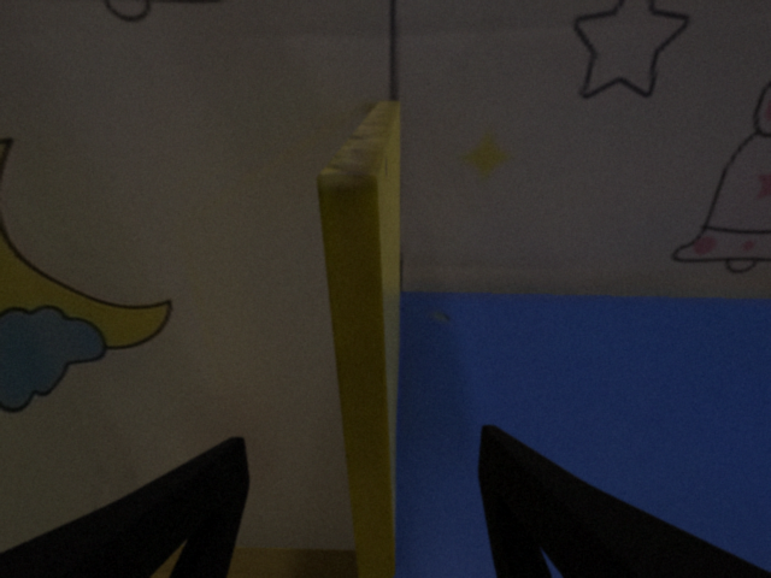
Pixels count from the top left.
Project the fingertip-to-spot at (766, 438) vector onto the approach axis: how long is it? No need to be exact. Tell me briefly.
Roughly 9cm.

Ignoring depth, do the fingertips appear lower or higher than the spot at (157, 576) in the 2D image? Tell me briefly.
In the 2D image, the fingertips appear higher than the spot at (157, 576).

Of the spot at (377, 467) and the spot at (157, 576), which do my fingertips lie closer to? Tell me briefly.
Nearer: the spot at (377, 467)

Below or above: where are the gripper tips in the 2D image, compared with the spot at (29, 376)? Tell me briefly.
The gripper tips appear below the spot at (29, 376) in the 2D image.

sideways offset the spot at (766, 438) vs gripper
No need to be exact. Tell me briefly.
Probably 19cm right.

